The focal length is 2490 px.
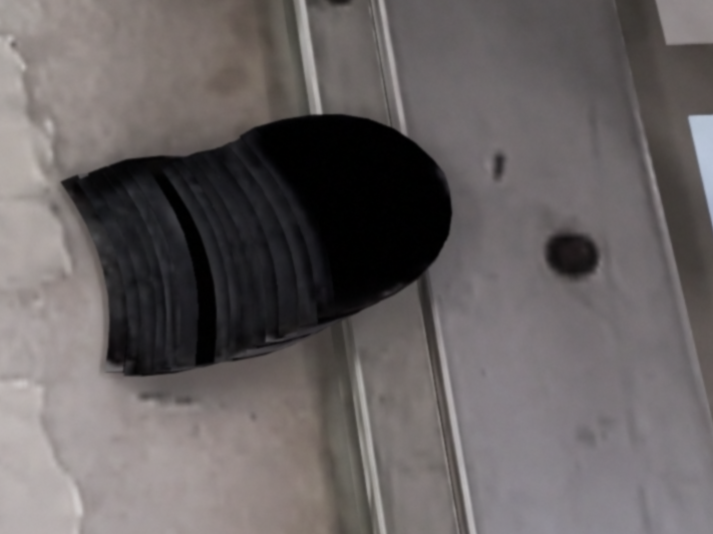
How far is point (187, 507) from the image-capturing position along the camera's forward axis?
56.0 centimetres

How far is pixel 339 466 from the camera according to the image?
1.869 feet

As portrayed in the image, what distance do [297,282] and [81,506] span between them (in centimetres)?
7.1

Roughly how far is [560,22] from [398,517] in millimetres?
147

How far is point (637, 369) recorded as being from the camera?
0.58 meters

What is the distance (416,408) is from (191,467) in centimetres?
5.3

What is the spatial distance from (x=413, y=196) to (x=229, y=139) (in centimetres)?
5.6

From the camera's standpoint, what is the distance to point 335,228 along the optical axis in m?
0.58

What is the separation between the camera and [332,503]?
22.22 inches

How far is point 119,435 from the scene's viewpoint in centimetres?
56.7

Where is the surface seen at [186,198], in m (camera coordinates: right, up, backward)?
(-0.040, 0.016, -0.590)

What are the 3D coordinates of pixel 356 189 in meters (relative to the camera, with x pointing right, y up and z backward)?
(0.000, 0.018, -0.582)

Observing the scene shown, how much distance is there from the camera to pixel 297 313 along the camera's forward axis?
567 mm

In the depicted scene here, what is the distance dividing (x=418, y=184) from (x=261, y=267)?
0.04 m

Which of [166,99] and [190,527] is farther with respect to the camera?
[166,99]

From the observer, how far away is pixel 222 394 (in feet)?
1.89

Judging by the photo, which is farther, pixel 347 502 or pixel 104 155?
pixel 104 155

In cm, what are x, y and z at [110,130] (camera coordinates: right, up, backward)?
(-6.0, 3.3, -61.1)

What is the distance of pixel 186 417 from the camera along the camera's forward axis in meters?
0.57

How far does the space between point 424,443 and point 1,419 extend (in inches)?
3.79

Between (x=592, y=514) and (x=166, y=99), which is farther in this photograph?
(x=166, y=99)
